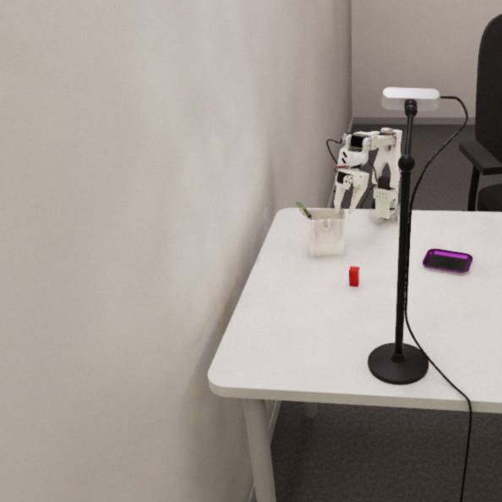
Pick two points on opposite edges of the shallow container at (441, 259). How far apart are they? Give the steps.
True size ≈ 10.8 cm
Opposite edges: (424, 257), (470, 264)
Apparent size = √((470 − 424)² + (264 − 257)²) = 47 px
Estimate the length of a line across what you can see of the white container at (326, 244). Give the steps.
True size ≈ 11.3 cm
Opposite edges: (325, 208), (325, 256)
Apparent size = 256 − 208 = 48 px
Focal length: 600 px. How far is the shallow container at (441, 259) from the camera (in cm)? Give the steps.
Distance from the camera = focal length × true size / apparent size = 600 × 10.8 / 47 = 137.9 cm
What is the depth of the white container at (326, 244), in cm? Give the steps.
Distance from the camera = focal length × true size / apparent size = 600 × 11.3 / 48 = 141.2 cm
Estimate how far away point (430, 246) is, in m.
1.464
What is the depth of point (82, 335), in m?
0.729
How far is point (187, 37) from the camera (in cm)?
104.8
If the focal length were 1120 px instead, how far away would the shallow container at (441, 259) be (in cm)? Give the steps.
Distance from the camera = focal length × true size / apparent size = 1120 × 10.8 / 47 = 257.4 cm
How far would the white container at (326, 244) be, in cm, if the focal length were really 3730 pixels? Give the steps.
Distance from the camera = focal length × true size / apparent size = 3730 × 11.3 / 48 = 878.1 cm
